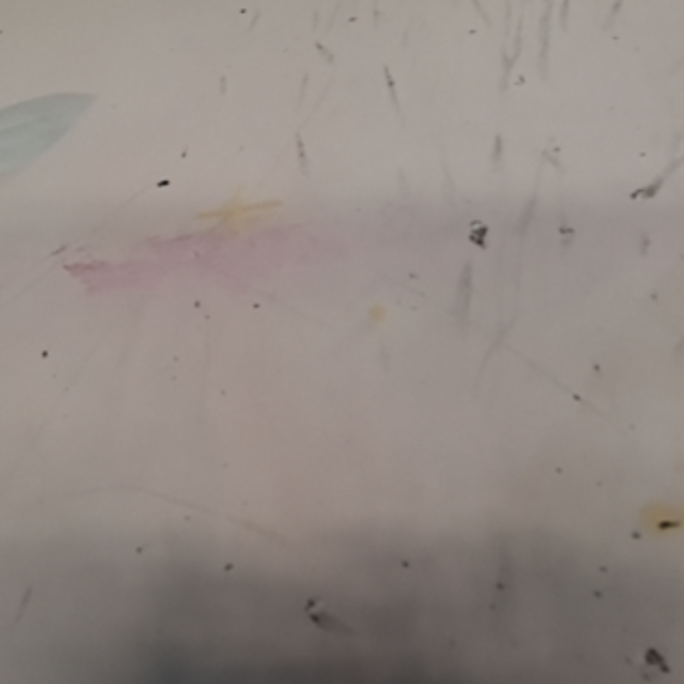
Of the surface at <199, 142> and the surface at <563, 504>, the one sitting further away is the surface at <199, 142>.
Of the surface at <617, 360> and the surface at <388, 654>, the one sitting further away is the surface at <617, 360>.
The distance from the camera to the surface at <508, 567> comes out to 16.9 centimetres.
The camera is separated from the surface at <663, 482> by 17.5 centimetres.
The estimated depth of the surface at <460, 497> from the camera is 17.8 centimetres.
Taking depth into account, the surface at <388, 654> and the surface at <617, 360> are 8.0 centimetres apart.
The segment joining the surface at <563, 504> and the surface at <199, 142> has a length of 14.8 centimetres.
